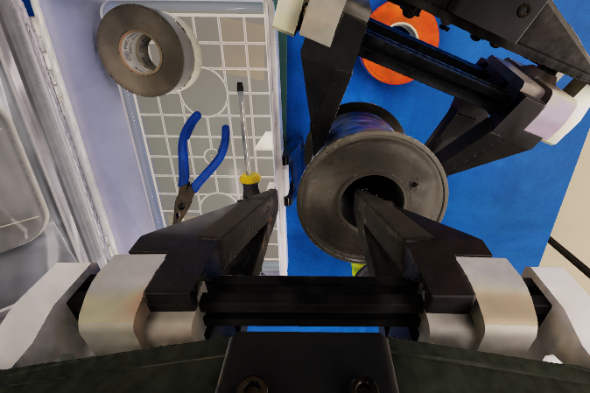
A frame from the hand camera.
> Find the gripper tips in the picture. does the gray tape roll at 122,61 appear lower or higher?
Higher
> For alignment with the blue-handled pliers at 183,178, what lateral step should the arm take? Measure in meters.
0.153 m to the left
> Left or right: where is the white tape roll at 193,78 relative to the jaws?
Left
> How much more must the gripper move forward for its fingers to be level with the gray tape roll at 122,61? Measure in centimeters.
Around 14.0 cm
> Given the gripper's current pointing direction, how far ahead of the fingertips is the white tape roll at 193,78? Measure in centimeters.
Around 16.4 cm
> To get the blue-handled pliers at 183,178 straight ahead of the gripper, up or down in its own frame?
Down
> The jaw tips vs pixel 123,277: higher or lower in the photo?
Higher
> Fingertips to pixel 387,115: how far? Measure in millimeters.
Around 94 mm
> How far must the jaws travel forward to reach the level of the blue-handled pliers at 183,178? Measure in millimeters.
Around 152 mm
